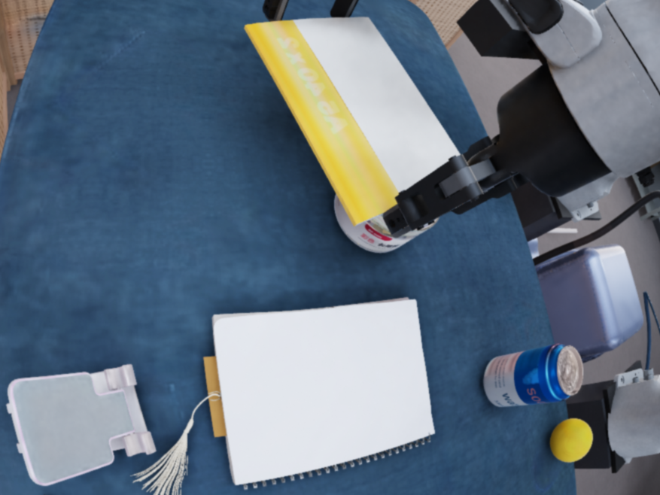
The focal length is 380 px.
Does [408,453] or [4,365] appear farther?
[408,453]

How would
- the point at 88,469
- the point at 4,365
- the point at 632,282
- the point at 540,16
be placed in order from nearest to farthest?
the point at 540,16 < the point at 88,469 < the point at 4,365 < the point at 632,282

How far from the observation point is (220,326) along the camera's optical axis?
12.12 inches

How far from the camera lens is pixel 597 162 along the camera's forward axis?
0.165 metres

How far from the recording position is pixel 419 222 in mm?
230

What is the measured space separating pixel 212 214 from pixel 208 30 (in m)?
0.281

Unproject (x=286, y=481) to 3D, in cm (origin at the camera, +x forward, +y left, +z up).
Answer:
(29.9, 3.7, -21.1)

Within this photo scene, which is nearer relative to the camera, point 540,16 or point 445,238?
point 540,16

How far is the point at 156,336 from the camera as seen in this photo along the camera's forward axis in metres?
0.300

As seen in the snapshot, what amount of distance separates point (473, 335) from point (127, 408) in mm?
386

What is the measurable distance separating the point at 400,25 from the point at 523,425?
0.710m

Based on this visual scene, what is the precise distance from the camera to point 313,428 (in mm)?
311

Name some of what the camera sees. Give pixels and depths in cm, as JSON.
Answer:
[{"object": "yellow ball", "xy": [579, 440], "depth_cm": 39.1}, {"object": "tan paper strip", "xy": [208, 368], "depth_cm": 29.9}, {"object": "open notebook", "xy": [377, 371], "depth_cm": 35.6}, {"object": "phone stand", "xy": [53, 450], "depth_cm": 16.0}]

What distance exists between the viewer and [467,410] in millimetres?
403

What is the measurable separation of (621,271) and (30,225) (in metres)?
0.957

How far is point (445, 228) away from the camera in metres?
0.486

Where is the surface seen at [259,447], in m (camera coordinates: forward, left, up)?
(0.286, 0.058, -0.168)

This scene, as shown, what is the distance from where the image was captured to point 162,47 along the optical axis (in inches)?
15.91
